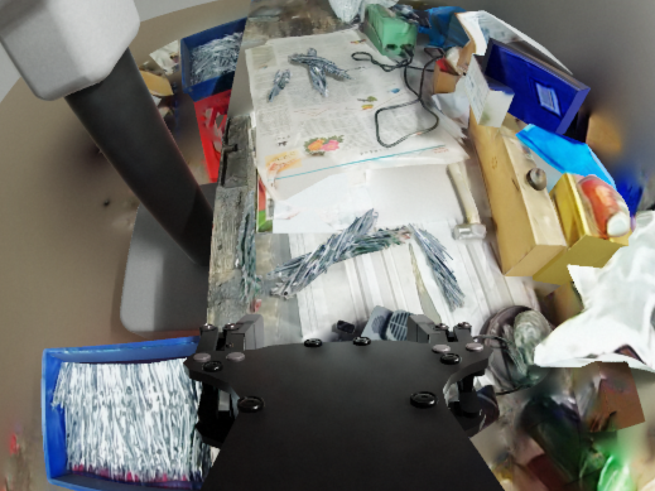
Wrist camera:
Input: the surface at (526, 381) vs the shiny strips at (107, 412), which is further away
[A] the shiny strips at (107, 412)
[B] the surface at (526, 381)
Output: [A] the shiny strips at (107, 412)
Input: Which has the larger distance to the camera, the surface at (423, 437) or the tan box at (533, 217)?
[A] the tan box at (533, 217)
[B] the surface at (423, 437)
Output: [A] the tan box at (533, 217)
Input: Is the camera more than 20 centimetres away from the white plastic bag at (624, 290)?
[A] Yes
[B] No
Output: [A] Yes
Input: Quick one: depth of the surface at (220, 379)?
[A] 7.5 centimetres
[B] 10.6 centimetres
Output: [A] 7.5 centimetres
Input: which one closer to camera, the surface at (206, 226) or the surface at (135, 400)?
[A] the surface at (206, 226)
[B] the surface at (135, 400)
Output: [B] the surface at (135, 400)
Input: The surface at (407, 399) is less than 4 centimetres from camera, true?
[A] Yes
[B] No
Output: [B] No
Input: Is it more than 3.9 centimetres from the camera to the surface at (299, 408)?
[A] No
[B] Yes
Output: [B] Yes
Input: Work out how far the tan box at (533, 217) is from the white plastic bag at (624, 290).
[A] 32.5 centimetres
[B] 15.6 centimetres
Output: [B] 15.6 centimetres
